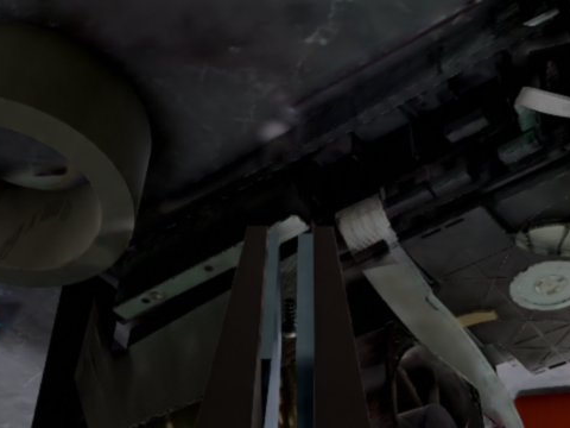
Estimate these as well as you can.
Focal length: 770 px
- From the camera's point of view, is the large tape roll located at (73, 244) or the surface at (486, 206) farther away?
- The large tape roll located at (73, 244).
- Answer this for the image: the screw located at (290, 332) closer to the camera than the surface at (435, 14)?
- Yes.
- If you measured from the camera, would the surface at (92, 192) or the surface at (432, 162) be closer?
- The surface at (432, 162).
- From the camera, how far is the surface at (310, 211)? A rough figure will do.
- 14 in.
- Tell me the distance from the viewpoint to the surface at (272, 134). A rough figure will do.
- 15 in.
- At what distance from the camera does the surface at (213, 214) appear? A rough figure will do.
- 16 in.
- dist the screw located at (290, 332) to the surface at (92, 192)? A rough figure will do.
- 10 in.
